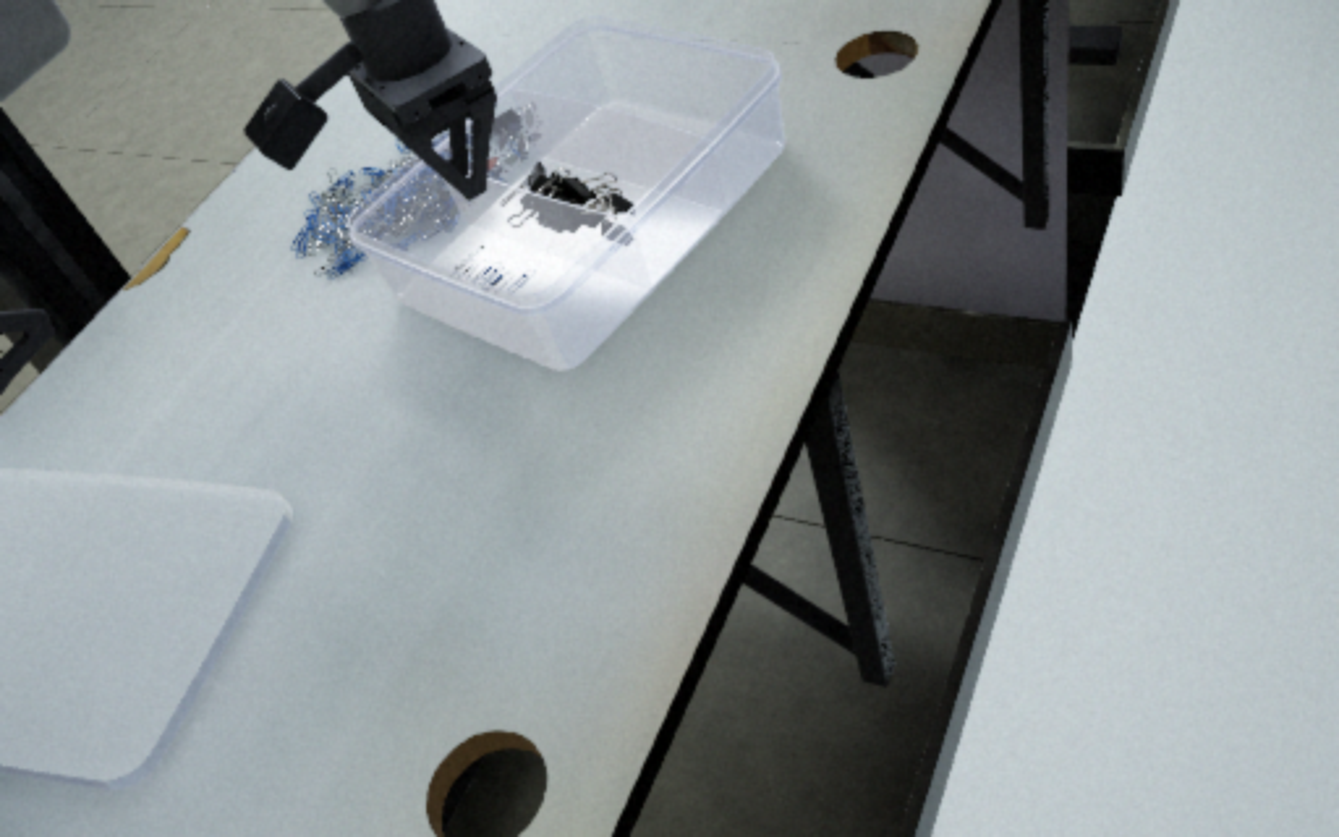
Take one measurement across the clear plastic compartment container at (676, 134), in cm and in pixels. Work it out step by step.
True span ~ 29.6 cm
Edges: (435, 318), (715, 39)
Span in the image = sqrt((715 - 435)**2 + (318 - 39)**2) = 395 px
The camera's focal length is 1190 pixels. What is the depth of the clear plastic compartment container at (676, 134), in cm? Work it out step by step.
Depth = focal length * true span / span in the image = 1190 * 29.6 / 395 = 89.2 cm
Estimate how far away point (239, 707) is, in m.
0.669
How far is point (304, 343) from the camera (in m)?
0.873
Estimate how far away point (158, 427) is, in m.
0.850
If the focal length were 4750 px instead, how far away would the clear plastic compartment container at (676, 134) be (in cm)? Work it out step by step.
Depth = focal length * true span / span in the image = 4750 * 29.6 / 395 = 355.9 cm
